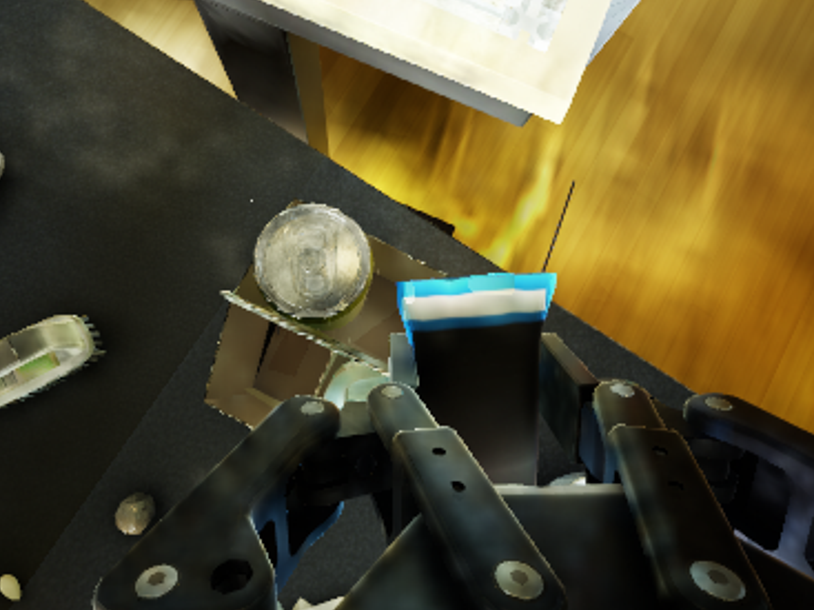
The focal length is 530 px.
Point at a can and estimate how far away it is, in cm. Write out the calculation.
Location: (329, 265)
Edges: (255, 245), (370, 283)
Apparent size = √((370 - 255)² + (283 - 245)²) = 121 px
Real size ≈ 5.7 cm
Depth = focal length × real size / apparent size = 530 × 5.7 / 121 = 25.0 cm
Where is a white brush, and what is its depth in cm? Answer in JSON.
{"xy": [29, 347], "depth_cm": 31.4}
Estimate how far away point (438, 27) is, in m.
0.380
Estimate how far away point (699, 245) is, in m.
1.193
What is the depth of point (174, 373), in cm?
37.7
